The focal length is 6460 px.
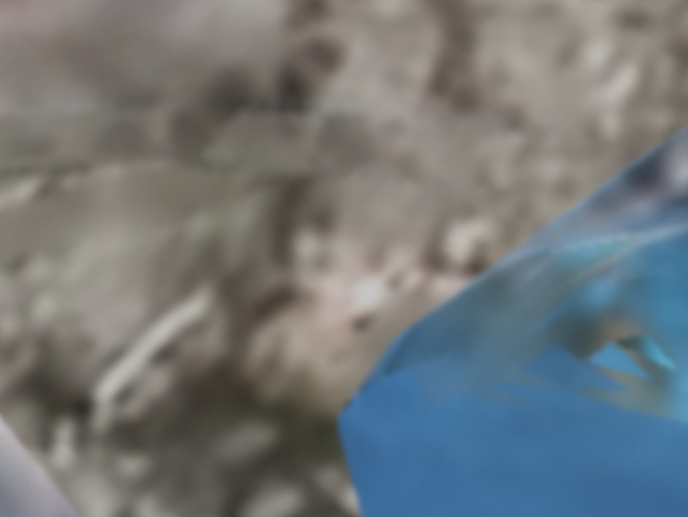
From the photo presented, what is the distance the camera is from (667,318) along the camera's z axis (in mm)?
628

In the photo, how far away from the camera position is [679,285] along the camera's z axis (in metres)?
0.632

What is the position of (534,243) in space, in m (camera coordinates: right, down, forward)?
(0.019, -0.001, 0.646)

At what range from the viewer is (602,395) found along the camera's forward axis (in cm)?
62.7

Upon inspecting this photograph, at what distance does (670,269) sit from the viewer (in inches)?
24.93

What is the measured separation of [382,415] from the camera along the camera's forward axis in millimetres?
640

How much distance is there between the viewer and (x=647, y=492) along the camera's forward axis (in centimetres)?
63.5

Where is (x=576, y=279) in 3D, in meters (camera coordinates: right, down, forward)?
(0.023, 0.002, 0.633)

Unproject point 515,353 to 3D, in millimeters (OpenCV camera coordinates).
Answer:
(17, 9, 632)

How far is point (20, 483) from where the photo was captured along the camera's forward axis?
48.4 cm

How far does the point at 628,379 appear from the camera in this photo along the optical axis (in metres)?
0.626

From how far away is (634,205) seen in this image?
649 mm
